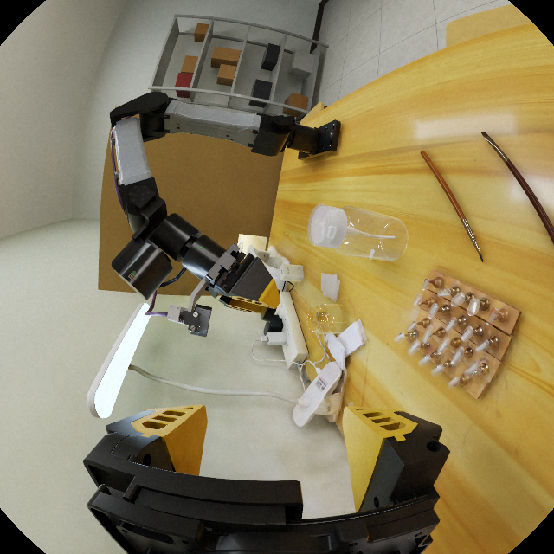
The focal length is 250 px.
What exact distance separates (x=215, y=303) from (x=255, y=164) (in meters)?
0.496

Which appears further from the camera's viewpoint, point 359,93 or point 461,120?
point 359,93

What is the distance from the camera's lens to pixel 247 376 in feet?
1.650

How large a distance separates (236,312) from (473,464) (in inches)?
29.30

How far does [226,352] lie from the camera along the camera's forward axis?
57.6 centimetres

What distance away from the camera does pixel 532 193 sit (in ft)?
0.377

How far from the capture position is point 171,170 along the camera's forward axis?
2.360 feet

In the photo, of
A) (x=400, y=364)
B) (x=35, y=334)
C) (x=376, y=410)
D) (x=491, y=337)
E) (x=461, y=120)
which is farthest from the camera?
(x=35, y=334)

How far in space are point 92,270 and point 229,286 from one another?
0.959 m

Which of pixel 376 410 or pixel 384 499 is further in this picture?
pixel 376 410

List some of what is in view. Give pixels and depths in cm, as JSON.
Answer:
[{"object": "brown brush", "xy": [503, 156], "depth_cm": 13.6}, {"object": "white desk lamp", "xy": [329, 396], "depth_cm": 35.8}, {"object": "wooden nail tip strip", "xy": [459, 348], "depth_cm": 16.5}]

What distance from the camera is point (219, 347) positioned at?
0.591m

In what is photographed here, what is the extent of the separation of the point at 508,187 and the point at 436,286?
0.124m

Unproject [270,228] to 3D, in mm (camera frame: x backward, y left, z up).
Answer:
(-879, 23, 172)

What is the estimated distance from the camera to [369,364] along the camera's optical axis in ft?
1.060

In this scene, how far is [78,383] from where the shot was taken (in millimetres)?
343

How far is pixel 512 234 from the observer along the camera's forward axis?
14.3cm

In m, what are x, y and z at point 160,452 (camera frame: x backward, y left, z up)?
(-0.070, 0.044, -0.066)
